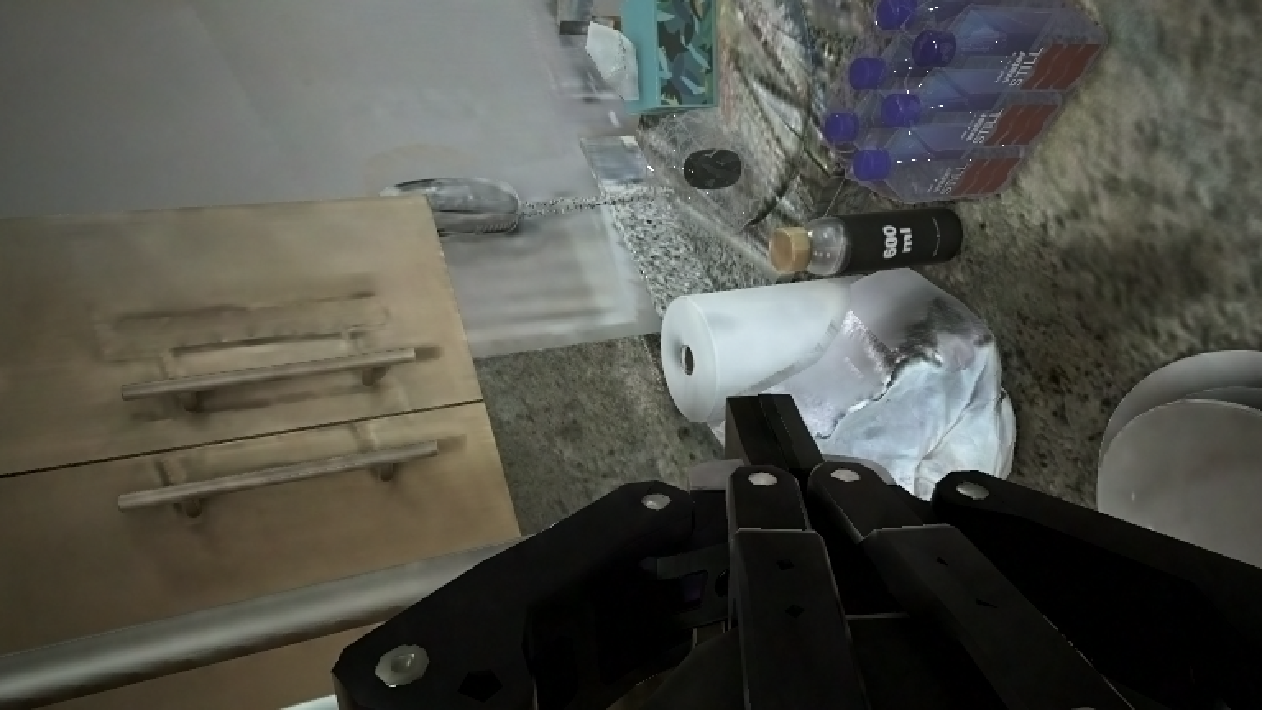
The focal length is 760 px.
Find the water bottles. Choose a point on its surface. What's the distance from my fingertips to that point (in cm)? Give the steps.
Where the fingertips would meet: at (755, 436), depth: about 17.0 cm
Water bottles: at (952, 59), depth: about 65.4 cm
Ahead = object depth - fingertip depth = 65.4 - 17.0 = 48.4 cm
Right of the fingertips: about 24.8 cm
Down from the fingertips: about -27.2 cm
Total distance = sqrt(ahead^2 + right^2 + down^2) = sqrt(48.4^2 + 24.8^2 + (-27.2)^2) = 60.8 cm
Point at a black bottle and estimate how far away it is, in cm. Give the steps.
Pixel: (809, 247)
Opposite edges: (862, 212), (869, 271)
Apparent size = sqrt((869 - 862)^2 + (271 - 212)^2) = 59 px
Actual size: about 6.6 cm
Depth = focal length * actual size / apparent size = 760 * 6.6 / 59 = 85.0 cm
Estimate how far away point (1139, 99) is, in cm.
68.3
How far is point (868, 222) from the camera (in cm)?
84.2
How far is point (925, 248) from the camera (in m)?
0.869
